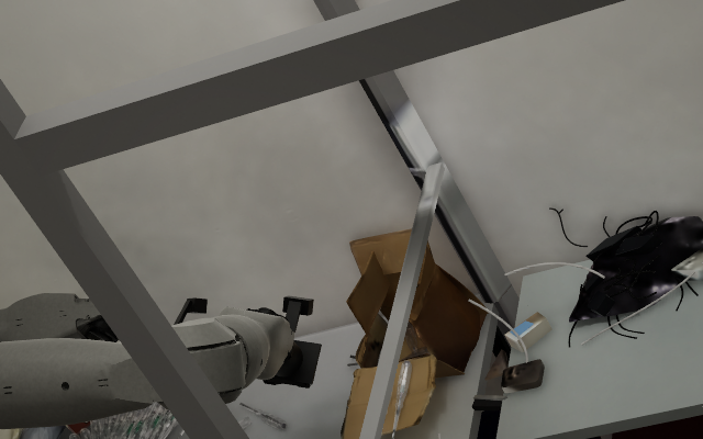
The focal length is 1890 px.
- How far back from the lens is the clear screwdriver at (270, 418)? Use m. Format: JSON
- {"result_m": 3.16}
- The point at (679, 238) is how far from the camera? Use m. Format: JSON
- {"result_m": 2.97}
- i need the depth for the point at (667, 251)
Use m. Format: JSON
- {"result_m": 2.97}
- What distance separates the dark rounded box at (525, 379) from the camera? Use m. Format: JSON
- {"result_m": 2.92}
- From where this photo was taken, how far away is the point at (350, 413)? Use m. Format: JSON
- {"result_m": 3.04}
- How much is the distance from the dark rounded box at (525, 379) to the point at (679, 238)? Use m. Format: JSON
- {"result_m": 0.33}
